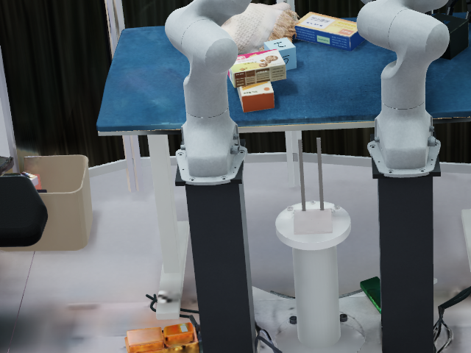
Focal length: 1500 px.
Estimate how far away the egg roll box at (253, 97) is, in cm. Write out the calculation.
True size ~ 9.4 cm
Endpoints: (240, 100), (273, 94)
Apparent size = sqrt((273 - 240)**2 + (100 - 94)**2) = 34 px
Depth = focal length * true size / apparent size = 1500 * 9.4 / 34 = 414.7 cm
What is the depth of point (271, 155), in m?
5.030
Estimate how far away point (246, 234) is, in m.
4.074
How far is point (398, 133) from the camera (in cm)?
375.9
